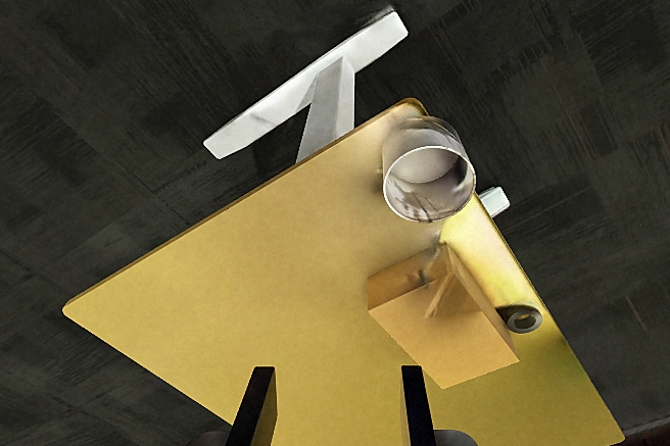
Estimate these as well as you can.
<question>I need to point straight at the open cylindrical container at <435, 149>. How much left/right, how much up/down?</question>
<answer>Go 9.4 centimeters to the right and 4.3 centimeters up.</answer>
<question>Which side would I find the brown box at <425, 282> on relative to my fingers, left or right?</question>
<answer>Right, judging by the image.</answer>
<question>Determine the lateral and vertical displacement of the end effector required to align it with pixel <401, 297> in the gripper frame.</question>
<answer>To line the gripper up with pixel <401, 297> in its own frame, it should move 5.9 centimeters to the right and 14.7 centimeters down.</answer>
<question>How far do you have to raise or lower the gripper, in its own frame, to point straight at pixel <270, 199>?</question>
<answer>The TCP, moving up or down in the end effector's frame to center on pixel <270, 199>, needs to go 2.4 centimeters down.</answer>
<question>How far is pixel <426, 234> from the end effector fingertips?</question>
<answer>It measures 42.3 centimeters.</answer>
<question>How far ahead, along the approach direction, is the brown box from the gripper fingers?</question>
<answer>36.2 centimeters from the fingertips.</answer>
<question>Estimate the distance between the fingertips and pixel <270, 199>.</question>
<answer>Something like 40.1 centimeters.</answer>
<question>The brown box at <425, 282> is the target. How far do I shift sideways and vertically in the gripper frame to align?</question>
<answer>The in-plane displacement from the gripper axis to the brown box at <425, 282> amounts to 8.8 centimeters to the right and 12.4 centimeters down.</answer>
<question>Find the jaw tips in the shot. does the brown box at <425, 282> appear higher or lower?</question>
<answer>The brown box at <425, 282> is higher in the shot.</answer>
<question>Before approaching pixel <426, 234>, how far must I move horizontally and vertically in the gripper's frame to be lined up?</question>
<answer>The sideways and vertical offset from the gripper's axis to pixel <426, 234> is 9.4 centimeters to the right and 7.6 centimeters down.</answer>
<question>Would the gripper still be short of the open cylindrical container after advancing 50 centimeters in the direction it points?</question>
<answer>nope</answer>
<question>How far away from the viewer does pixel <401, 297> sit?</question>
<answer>54.3 centimeters or so.</answer>
